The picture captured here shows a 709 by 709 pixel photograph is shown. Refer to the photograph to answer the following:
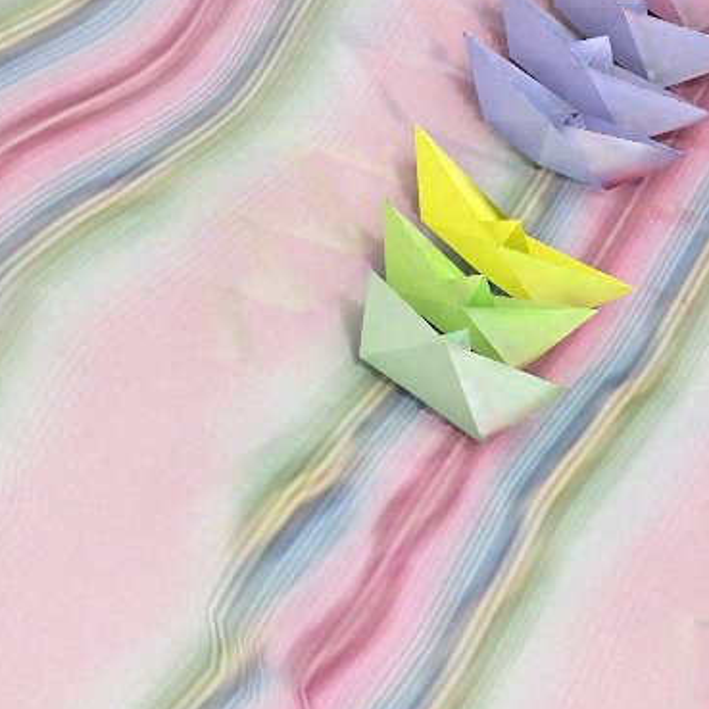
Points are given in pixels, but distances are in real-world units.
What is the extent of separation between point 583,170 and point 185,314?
0.522 feet

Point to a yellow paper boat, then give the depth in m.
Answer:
(500,260), 1.207 m

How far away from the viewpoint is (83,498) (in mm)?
1112

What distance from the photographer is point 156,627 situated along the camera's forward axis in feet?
3.567

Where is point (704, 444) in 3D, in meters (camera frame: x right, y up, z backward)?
(0.112, -0.029, -1.203)

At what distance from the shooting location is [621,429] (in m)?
1.198

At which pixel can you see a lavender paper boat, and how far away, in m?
(619, 18), 1.278 m

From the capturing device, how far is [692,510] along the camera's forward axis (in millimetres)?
1179

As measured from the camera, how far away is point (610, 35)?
4.214 ft

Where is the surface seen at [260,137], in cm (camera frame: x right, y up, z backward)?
(-3.1, 7.1, -123.0)

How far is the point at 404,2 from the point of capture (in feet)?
4.214

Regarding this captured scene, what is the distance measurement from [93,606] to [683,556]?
193 mm

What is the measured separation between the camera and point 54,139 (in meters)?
1.203

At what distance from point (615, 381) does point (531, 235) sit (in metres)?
0.061

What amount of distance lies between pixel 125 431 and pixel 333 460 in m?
0.065

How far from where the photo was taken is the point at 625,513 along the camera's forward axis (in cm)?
116.9
